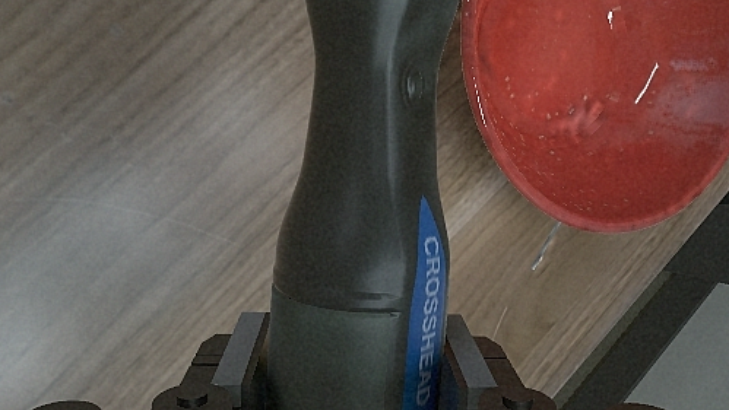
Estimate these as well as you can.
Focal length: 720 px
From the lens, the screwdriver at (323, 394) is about 12 centimetres away.
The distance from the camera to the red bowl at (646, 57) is 36 centimetres.
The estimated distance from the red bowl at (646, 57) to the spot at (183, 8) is 23 centimetres.
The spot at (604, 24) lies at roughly 36 centimetres from the camera.
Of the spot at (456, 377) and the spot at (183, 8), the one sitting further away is the spot at (183, 8).
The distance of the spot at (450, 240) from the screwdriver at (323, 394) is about 22 centimetres.
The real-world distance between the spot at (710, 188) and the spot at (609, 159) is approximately 10 centimetres.
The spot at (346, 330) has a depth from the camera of 12 centimetres.
